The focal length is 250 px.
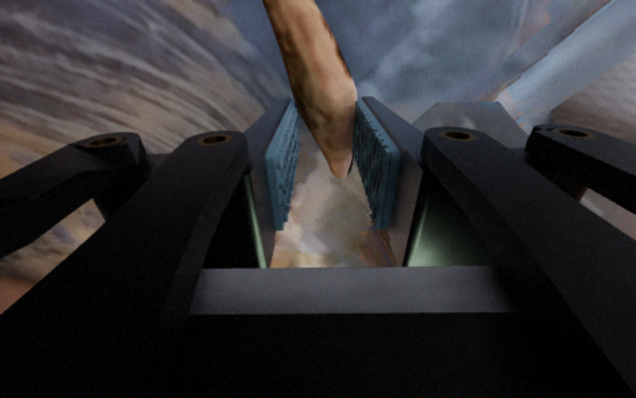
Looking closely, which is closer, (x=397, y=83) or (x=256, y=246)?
(x=256, y=246)

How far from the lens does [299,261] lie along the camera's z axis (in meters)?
0.196

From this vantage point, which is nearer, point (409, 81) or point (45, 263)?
point (409, 81)

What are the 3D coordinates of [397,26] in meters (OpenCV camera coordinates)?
(0.037, -0.079, 0.116)

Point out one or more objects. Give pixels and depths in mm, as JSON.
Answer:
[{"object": "sweet potato", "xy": [323, 57], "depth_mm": 88}]

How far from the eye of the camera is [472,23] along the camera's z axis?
11.6 centimetres

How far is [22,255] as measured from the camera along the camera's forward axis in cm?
19.4

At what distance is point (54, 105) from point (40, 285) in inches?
6.99

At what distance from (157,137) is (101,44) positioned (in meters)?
0.047

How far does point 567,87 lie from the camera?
0.425ft

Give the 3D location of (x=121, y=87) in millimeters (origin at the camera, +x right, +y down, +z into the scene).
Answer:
(-101, -58, 130)

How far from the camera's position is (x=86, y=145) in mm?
44

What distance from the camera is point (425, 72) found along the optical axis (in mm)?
126

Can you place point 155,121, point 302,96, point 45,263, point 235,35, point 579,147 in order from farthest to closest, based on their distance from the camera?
point 45,263
point 155,121
point 235,35
point 302,96
point 579,147

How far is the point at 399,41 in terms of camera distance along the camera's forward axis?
0.119 m

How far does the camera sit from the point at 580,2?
0.366 feet

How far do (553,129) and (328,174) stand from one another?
116 millimetres

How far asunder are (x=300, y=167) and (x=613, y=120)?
150mm
